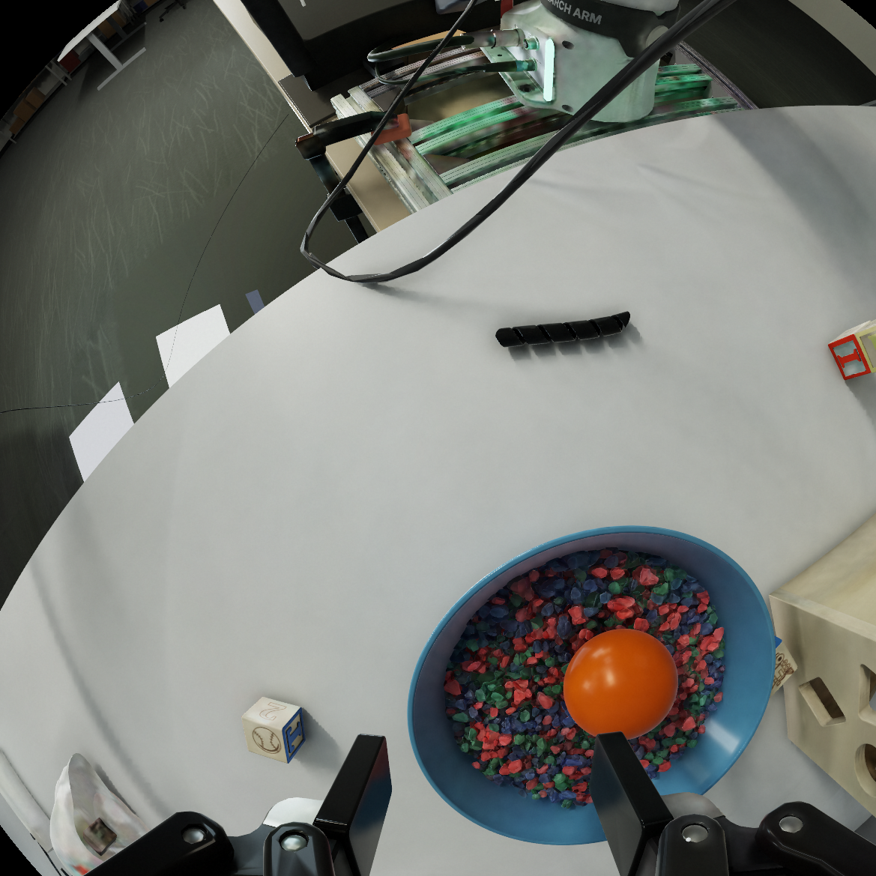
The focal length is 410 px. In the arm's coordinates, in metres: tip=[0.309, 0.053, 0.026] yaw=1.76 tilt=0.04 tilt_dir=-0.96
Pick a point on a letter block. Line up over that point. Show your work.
Letter block: at (279, 724)
Going straight down, the gripper lands at: (493, 646)
Error right in the image ≈ -0.128 m
Error up in the image ≈ -0.073 m
Image right, in the arm's axes = (cos(yaw), sin(yaw)) = (cos(1.76), sin(1.76)) = (-0.188, 0.982)
Image up, in the arm's axes = (-sin(yaw), cos(yaw)) = (-0.982, -0.188)
Move = error right × image right + error up × image up = -0.128 × (-0.188, 0.982) + (-0.073) × (-0.982, -0.188) = (0.096, -0.112) m
Goal = tip + move = (0.309, 0.053) + (0.096, -0.112) = (0.405, -0.059) m
Length of the move = √(0.096² + (-0.112)²) = 0.148 m
Lined up before the move (within 0.02 m)? 0.148 ≥ 0.02, so no
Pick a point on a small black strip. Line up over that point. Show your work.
Small black strip: at (611, 324)
Going straight down, the gripper lands at: (493, 646)
Error right in the image ≈ 0.065 m
Error up in the image ≈ 0.161 m
Image right, in the arm's axes = (cos(yaw), sin(yaw)) = (cos(1.76), sin(1.76)) = (-0.188, 0.982)
Image up, in the arm's axes = (-sin(yaw), cos(yaw)) = (-0.982, -0.188)
Move = error right × image right + error up × image up = 0.065 × (-0.188, 0.982) + 0.161 × (-0.982, -0.188) = (-0.170, 0.034) m
Goal = tip + move = (0.309, 0.053) + (-0.170, 0.034) = (0.139, 0.087) m
Length of the move = √((-0.170)² + 0.034²) = 0.173 m
Lined up before the move (within 0.02 m)? 0.173 ≥ 0.02, so no
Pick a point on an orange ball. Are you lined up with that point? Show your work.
Orange ball: at (616, 671)
Going straight down, the gripper lands at: (493, 646)
Error right in the image ≈ 0.048 m
Error up in the image ≈ 0.001 m
Image right, in the arm's axes = (cos(yaw), sin(yaw)) = (cos(1.76), sin(1.76)) = (-0.188, 0.982)
Image up, in the arm's axes = (-sin(yaw), cos(yaw)) = (-0.982, -0.188)
Move = error right × image right + error up × image up = 0.048 × (-0.188, 0.982) + 0.001 × (-0.982, -0.188) = (-0.010, 0.047) m
Goal = tip + move = (0.309, 0.053) + (-0.010, 0.047) = (0.299, 0.100) m
Length of the move = √((-0.010)² + 0.047²) = 0.048 m
Lined up (within 0.02 m)? 0.048 ≥ 0.02, so no
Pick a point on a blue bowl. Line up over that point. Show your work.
Blue bowl: at (503, 805)
Going straight down, the gripper lands at: (493, 646)
Error right in the image ≈ 0.007 m
Error up in the image ≈ -0.096 m
Image right, in the arm's axes = (cos(yaw), sin(yaw)) = (cos(1.76), sin(1.76)) = (-0.188, 0.982)
Image up, in the arm's axes = (-sin(yaw), cos(yaw)) = (-0.982, -0.188)
Move = error right × image right + error up × image up = 0.007 × (-0.188, 0.982) + (-0.096) × (-0.982, -0.188) = (0.093, 0.025) m
Goal = tip + move = (0.309, 0.053) + (0.093, 0.025) = (0.402, 0.078) m
Length of the move = √(0.093² + 0.025²) = 0.096 m
Lined up before the move (within 0.02 m)? 0.096 ≥ 0.02, so no
